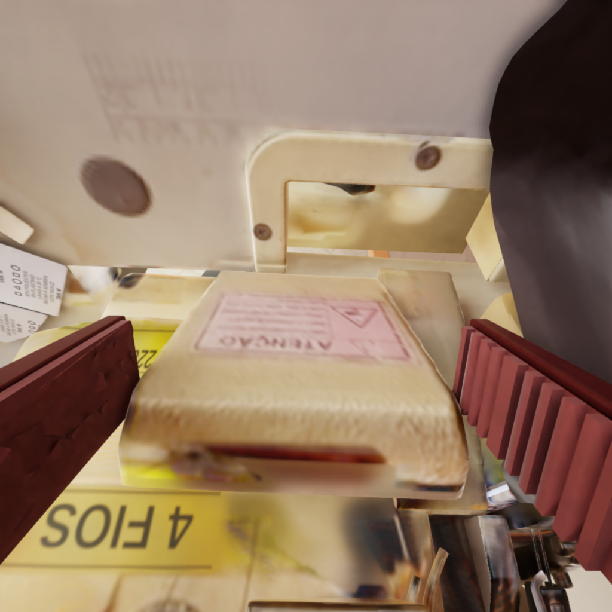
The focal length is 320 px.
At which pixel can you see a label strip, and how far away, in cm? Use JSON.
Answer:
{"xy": [25, 283], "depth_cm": 17.1}

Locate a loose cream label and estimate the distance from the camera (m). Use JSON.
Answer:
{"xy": [12, 231], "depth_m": 0.147}

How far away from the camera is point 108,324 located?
70 millimetres

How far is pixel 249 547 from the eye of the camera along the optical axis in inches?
4.26

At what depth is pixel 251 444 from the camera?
0.069m

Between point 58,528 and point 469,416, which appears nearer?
point 469,416

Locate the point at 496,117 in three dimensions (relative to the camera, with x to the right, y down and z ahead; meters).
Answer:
(0.063, -0.062, 0.105)

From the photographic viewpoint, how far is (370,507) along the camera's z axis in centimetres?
11.8

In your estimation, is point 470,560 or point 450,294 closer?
point 470,560

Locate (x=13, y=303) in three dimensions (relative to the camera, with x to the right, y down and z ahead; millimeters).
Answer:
(-168, -2, 184)

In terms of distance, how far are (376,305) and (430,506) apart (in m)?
0.077

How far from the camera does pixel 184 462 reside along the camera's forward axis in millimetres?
68

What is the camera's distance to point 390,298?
0.130 metres

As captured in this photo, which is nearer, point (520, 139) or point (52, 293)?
point (520, 139)

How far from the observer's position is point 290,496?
11.9cm

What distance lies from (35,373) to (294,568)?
0.334ft

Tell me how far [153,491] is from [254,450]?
0.076 m

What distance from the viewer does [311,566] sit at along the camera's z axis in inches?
4.19

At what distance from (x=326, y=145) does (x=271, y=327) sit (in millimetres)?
69
